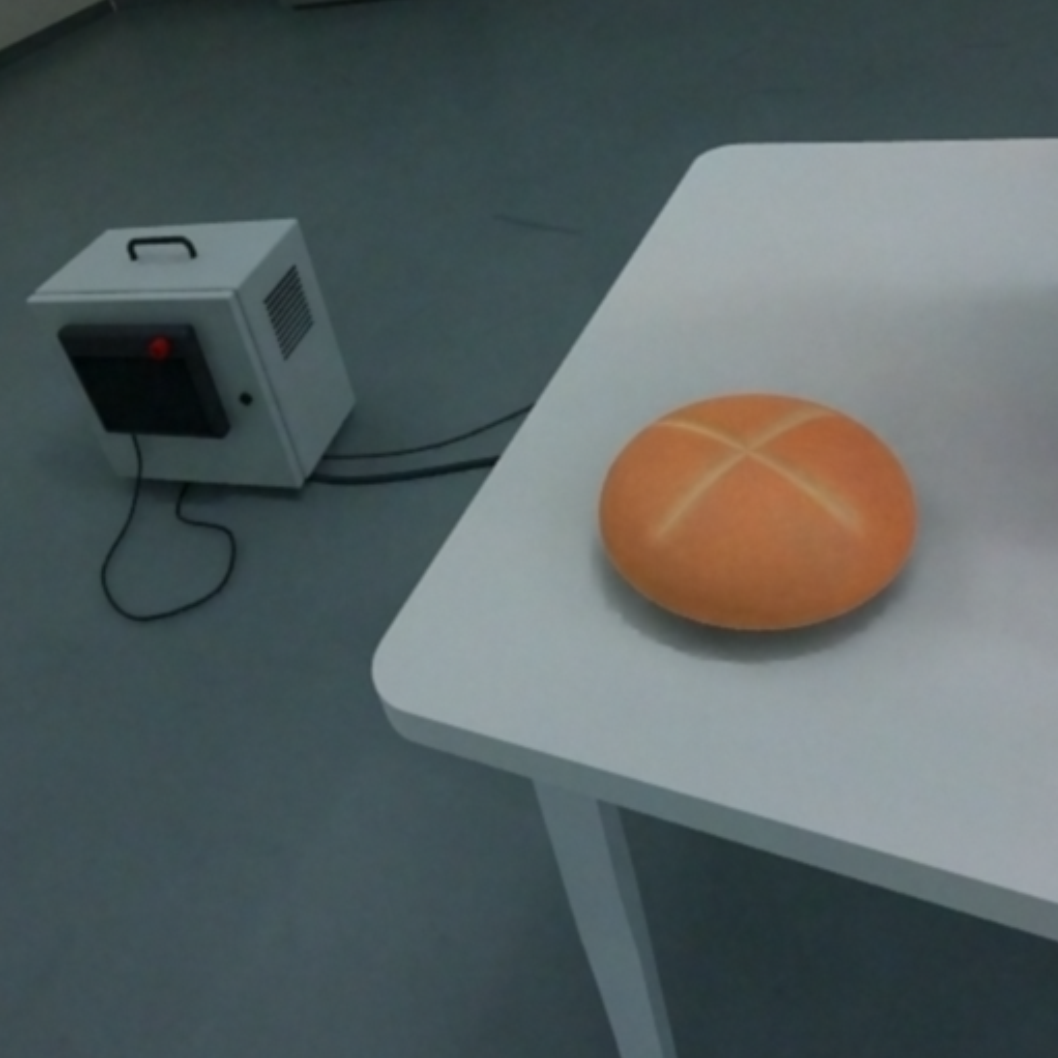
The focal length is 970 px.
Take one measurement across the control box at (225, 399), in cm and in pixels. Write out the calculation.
True size ≈ 49.7 cm
Endpoints: (96, 434), (345, 368)
Size in pixels = √((345 − 96)² + (434 − 368)²) = 258 px
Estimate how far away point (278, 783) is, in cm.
133.7
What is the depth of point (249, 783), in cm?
134.7
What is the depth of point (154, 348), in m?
1.595
